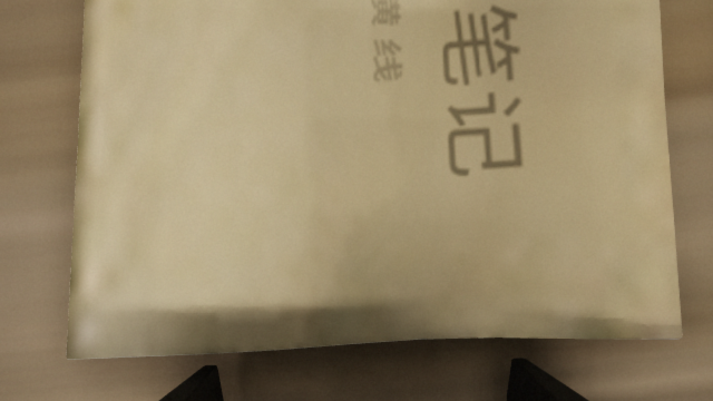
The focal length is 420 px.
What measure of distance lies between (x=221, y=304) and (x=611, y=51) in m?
0.102

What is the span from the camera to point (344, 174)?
9.9 cm

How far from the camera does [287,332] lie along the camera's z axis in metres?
0.094

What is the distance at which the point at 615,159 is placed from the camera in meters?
0.090

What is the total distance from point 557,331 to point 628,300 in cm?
1.5

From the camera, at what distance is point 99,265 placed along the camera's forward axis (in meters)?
0.098

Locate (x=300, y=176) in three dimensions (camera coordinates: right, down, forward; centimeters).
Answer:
(-1.3, -0.6, 9.8)

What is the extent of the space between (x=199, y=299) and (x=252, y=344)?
1.6 cm

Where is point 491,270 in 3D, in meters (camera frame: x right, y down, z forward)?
(0.030, 0.016, 0.095)

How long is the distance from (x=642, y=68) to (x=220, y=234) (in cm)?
9.9

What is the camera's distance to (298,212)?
0.320ft

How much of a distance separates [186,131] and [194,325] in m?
0.044

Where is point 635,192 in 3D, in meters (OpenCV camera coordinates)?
(0.058, -0.002, 0.088)

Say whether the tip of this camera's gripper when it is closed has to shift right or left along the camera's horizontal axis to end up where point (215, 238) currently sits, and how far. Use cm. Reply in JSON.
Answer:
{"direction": "left", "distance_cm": 3.4}

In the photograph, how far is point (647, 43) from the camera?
0.091 metres

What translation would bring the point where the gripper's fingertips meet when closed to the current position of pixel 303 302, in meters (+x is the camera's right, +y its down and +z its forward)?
(-0.014, -0.021, -0.008)

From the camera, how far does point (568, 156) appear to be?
0.305 feet

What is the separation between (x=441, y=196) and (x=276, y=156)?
0.039 m

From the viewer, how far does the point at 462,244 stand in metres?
0.097

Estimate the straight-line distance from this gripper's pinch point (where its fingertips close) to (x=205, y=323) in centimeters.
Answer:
4.1

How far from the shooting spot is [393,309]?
9.6 cm
